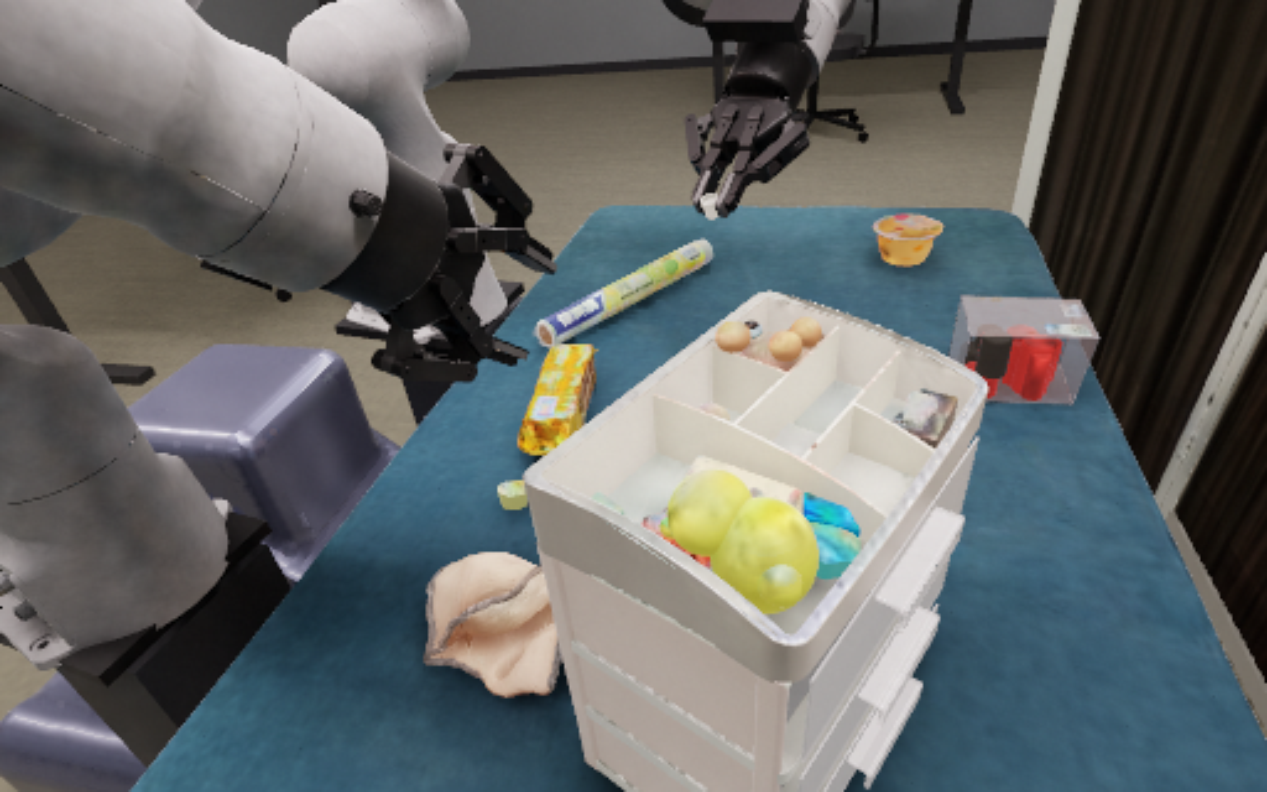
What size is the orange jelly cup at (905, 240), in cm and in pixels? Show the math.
Real size ≈ 6.9 cm
Edge pixels: (879, 240), (932, 240)
Apparent size = 932 − 879 = 53 px
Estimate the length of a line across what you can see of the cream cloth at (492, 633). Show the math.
Real size ≈ 10.4 cm
Edge pixels: (490, 692), (497, 552)
Apparent size = √((497 − 490)² + (692 − 552)²) = 140 px
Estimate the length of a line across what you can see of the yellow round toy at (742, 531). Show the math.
Real size ≈ 6.5 cm
Edge pixels: (680, 481), (811, 586)
Apparent size = √((811 − 680)² + (586 − 481)²) = 168 px
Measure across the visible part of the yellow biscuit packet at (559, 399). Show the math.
Real size ≈ 5.7 cm
Edge pixels: (534, 390), (586, 409)
Apparent size = √((586 − 534)² + (409 − 390)²) = 55 px
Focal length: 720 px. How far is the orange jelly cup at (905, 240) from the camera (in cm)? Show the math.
Depth = focal length × real size ÷ apparent size = 720 × 6.9 ÷ 53 = 93.7 cm
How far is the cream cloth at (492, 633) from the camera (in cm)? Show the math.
Depth = focal length × real size ÷ apparent size = 720 × 10.4 ÷ 140 = 53.5 cm
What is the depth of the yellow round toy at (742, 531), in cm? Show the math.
Depth = focal length × real size ÷ apparent size = 720 × 6.5 ÷ 168 = 27.9 cm
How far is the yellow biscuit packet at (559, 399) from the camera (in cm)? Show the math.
Depth = focal length × real size ÷ apparent size = 720 × 5.7 ÷ 55 = 74.6 cm
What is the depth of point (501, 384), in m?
0.843
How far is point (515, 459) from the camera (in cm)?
72.6
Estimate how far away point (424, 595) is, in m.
0.591
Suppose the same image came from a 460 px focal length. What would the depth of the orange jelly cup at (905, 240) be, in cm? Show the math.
Depth = focal length × real size ÷ apparent size = 460 × 6.9 ÷ 53 = 59.9 cm
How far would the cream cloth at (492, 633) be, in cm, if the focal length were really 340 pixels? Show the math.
Depth = focal length × real size ÷ apparent size = 340 × 10.4 ÷ 140 = 25.3 cm
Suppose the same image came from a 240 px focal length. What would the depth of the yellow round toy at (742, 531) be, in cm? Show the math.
Depth = focal length × real size ÷ apparent size = 240 × 6.5 ÷ 168 = 9.3 cm
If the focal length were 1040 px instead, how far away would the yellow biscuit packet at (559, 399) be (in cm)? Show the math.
Depth = focal length × real size ÷ apparent size = 1040 × 5.7 ÷ 55 = 107.8 cm
